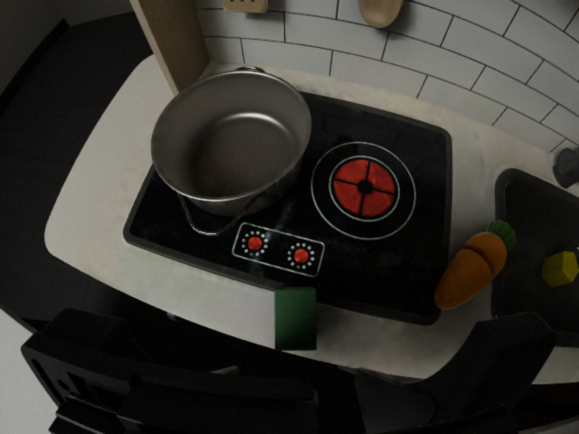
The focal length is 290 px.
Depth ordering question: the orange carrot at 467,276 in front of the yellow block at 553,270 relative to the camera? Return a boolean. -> True
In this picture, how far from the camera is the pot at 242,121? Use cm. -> Looks like 26.1 cm.
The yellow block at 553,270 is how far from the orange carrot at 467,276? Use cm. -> Roughly 20.3 cm in a straight line.
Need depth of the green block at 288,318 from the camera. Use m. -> Estimated at 0.167 m.
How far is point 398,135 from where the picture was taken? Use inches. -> About 10.0 in from the camera.
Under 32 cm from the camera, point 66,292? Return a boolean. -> False
